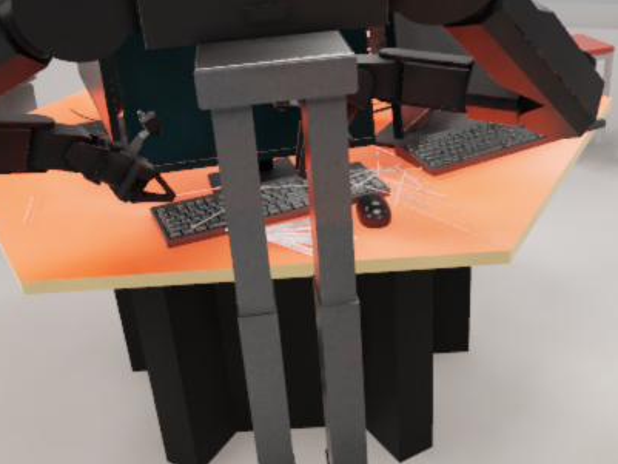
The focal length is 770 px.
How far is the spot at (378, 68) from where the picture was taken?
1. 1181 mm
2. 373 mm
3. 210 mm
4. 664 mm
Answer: 1
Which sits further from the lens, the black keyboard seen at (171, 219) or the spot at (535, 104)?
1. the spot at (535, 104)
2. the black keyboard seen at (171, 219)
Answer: 2
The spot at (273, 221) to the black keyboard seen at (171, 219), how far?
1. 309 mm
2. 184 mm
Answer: 2
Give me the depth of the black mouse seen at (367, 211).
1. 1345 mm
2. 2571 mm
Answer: 1
